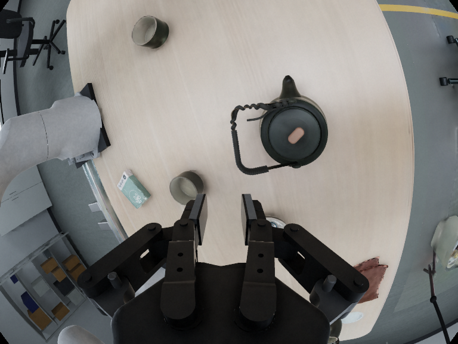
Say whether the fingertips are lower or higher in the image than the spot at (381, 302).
higher
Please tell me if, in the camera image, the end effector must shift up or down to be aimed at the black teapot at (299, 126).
up
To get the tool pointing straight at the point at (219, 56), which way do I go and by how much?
0.012 meters to the left, then 0.152 meters up
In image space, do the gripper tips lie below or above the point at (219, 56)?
below
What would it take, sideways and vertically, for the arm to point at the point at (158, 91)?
0.124 meters to the left, then 0.104 meters up
